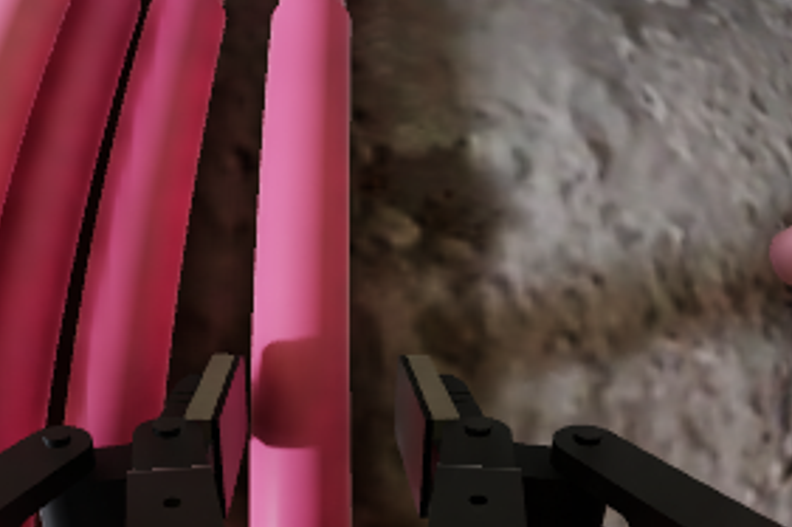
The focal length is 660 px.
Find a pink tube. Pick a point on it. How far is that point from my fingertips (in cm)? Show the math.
Where the fingertips would meet: pixel (321, 403), depth ≈ 14.7 cm
Pink tube: pixel (291, 181), depth ≈ 16.8 cm
Forward = object depth - fingertip depth = 16.8 - 14.7 = 2.1 cm
Right of the fingertips ≈ -0.9 cm
Down from the fingertips ≈ -5.2 cm
Total distance = √(forward² + right² + down²) = √(2.1² + (-0.9)² + (-5.2)²) = 5.7 cm
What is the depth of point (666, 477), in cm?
9.1
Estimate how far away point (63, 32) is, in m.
0.173
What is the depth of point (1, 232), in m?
0.150
